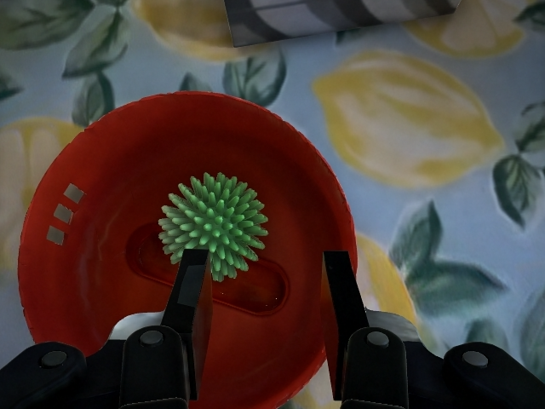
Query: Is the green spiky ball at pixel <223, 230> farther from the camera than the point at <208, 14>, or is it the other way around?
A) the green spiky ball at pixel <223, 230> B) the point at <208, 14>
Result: B
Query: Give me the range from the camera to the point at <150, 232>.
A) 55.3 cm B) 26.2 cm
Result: B
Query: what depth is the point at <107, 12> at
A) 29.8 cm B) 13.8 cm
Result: A
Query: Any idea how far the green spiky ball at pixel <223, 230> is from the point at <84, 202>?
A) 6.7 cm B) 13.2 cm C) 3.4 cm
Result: A
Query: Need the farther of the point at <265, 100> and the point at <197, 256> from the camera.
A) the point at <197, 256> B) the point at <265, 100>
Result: B
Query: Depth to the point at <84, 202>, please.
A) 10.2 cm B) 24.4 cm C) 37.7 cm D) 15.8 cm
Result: B
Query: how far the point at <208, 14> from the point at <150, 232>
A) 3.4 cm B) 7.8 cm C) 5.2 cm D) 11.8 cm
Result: D
